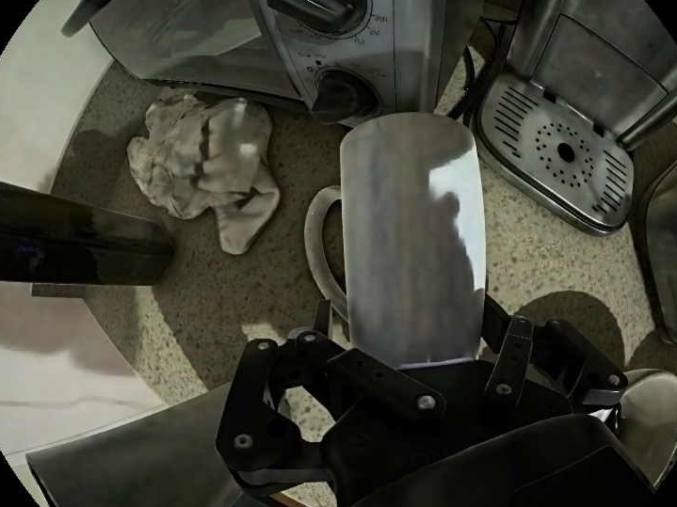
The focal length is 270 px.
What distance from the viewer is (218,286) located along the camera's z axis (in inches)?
9.01

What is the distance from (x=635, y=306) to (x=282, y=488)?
291 millimetres

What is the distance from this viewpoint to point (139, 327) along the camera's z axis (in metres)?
0.254

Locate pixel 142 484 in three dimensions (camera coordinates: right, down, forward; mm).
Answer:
(-82, 97, 62)

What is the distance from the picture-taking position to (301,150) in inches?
8.80

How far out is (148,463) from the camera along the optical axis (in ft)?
0.243

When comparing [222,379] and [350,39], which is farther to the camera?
[222,379]

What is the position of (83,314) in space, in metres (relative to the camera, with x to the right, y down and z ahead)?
(-0.449, 0.108, 0.320)

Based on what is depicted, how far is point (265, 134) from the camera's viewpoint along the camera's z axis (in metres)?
0.222

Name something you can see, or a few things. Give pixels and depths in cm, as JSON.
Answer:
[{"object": "white mug", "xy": [440, 272], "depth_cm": 11.2}, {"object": "dark rectangular bottle", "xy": [138, 253], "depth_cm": 20.1}]

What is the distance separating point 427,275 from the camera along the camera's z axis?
11.2 cm

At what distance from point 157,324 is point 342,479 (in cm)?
28.1

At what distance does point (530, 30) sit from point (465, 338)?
219 millimetres

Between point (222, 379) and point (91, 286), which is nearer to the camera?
point (222, 379)

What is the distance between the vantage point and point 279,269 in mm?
216

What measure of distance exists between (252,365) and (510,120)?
23.1cm

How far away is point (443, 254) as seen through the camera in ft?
0.367

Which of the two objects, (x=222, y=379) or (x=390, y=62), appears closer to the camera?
(x=390, y=62)
